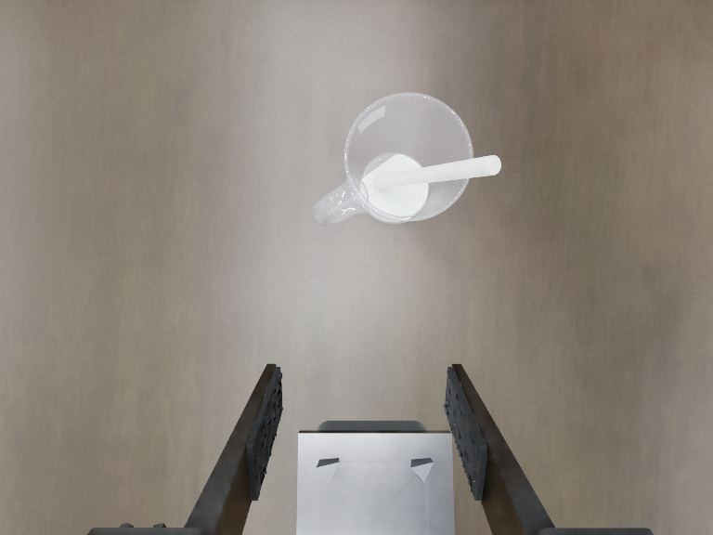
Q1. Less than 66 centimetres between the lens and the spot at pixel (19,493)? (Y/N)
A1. Y

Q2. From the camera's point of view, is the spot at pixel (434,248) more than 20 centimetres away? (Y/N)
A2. Y

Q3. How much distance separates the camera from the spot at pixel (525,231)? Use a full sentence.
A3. Seen from the camera, the spot at pixel (525,231) lies at a depth of 37.6 centimetres.

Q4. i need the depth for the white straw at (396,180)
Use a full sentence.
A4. Looking through the camera, the white straw at (396,180) is about 32.7 centimetres away.

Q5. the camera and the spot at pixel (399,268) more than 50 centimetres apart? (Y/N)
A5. N

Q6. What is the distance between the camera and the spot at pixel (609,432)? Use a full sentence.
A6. Looking through the camera, the spot at pixel (609,432) is about 37.4 centimetres away.

